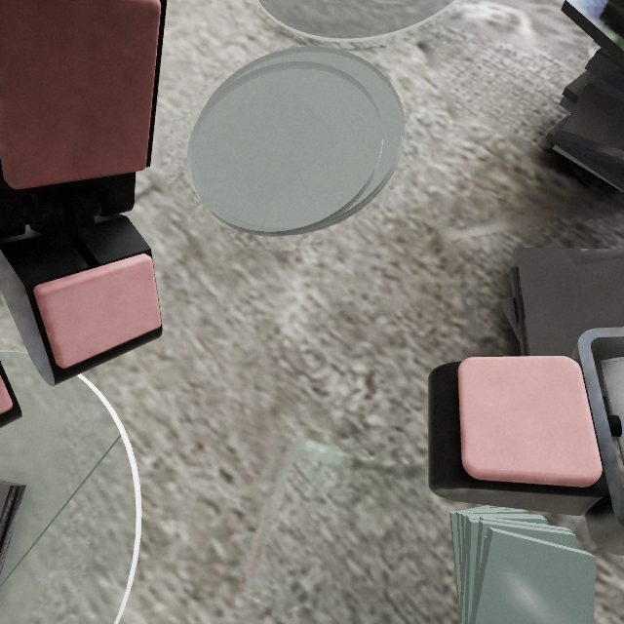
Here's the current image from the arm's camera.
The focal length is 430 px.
required jaw opening for the small glass disc near (314, 132) (metres) = 0.099
sensor-to-small glass disc near (314, 132) distance (metres) = 0.210
